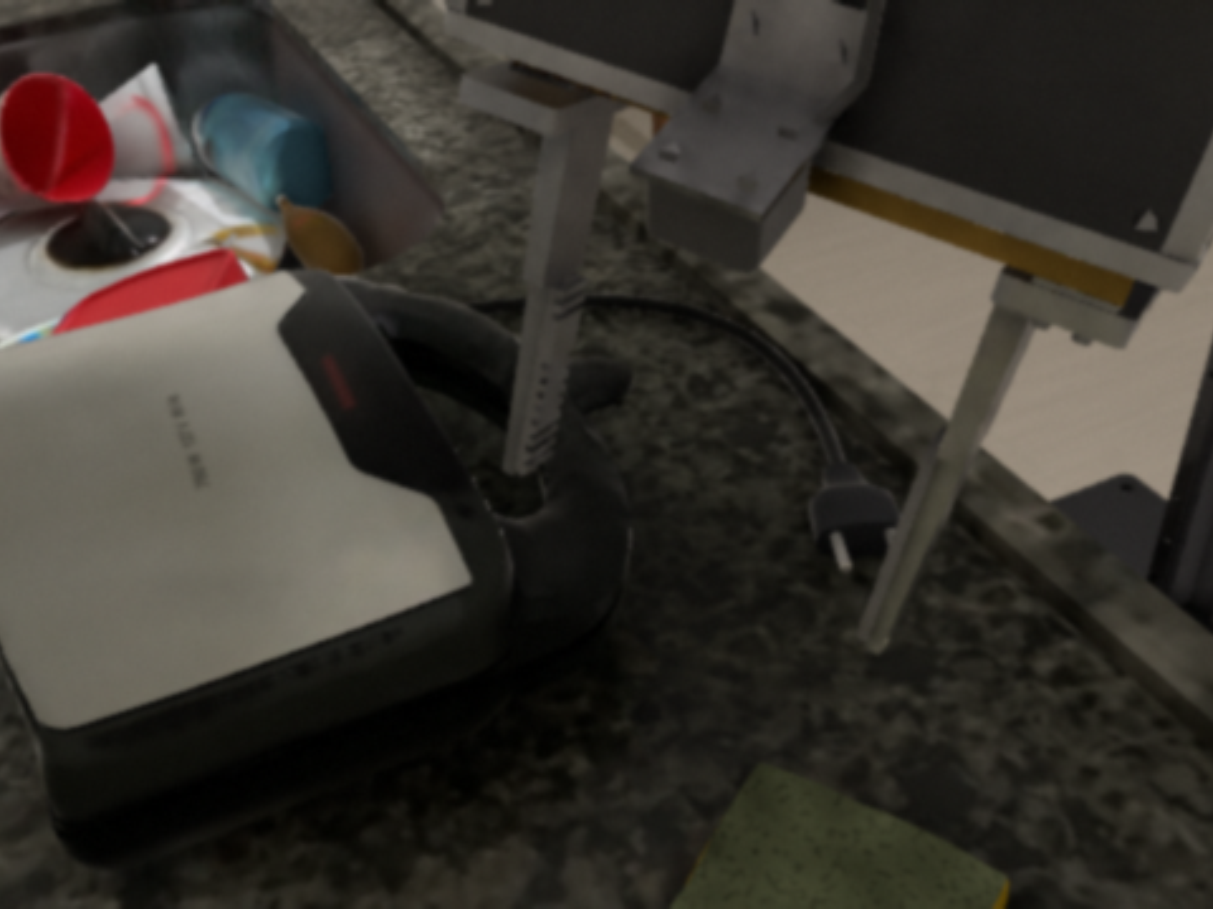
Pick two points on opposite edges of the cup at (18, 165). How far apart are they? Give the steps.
True size ≈ 8.0 cm
Edges: (9, 88), (24, 209)
Size in pixels = √((24 − 9)² + (209 − 88)²) = 122 px
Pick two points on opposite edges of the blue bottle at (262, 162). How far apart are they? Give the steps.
True size ≈ 6.3 cm
Edges: (247, 194), (288, 111)
Size in pixels = √((288 − 247)² + (194 − 111)²) = 93 px
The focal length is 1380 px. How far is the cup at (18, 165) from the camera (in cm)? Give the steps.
Distance from the camera = focal length × true size ÷ size in pixels = 1380 × 8.0 ÷ 122 = 90.5 cm
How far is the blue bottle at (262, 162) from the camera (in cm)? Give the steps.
Distance from the camera = focal length × true size ÷ size in pixels = 1380 × 6.3 ÷ 93 = 93.5 cm
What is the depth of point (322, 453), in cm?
43.3
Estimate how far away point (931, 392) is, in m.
2.024
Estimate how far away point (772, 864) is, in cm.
37.2
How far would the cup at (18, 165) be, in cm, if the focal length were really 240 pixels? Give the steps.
Distance from the camera = focal length × true size ÷ size in pixels = 240 × 8.0 ÷ 122 = 15.7 cm
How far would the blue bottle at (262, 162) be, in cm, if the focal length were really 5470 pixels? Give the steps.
Distance from the camera = focal length × true size ÷ size in pixels = 5470 × 6.3 ÷ 93 = 370.5 cm
